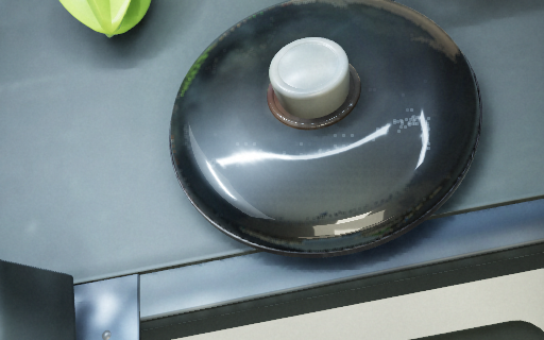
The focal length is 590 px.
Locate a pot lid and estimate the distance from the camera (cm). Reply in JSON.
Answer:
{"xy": [340, 177], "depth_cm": 18.8}

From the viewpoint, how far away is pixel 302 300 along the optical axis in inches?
7.77

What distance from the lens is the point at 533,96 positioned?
0.21 metres

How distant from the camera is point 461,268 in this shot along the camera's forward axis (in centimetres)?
19.1

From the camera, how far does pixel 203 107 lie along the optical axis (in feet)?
0.70

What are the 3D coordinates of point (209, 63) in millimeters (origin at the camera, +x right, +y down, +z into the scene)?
(-24, -41, 227)

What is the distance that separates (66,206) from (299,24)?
11.3 cm

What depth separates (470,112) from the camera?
0.640ft

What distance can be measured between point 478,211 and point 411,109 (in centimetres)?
4.0

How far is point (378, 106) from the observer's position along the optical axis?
7.81 inches

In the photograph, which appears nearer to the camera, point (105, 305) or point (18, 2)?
point (105, 305)

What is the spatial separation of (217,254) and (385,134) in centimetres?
6.9

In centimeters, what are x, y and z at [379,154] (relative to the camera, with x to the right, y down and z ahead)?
(3.5, -0.5, 18.9)

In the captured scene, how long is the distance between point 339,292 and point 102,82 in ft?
0.45

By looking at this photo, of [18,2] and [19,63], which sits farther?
[18,2]

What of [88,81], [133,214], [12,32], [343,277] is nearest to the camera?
[343,277]

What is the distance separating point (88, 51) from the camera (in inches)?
10.48

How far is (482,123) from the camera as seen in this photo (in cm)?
20.6
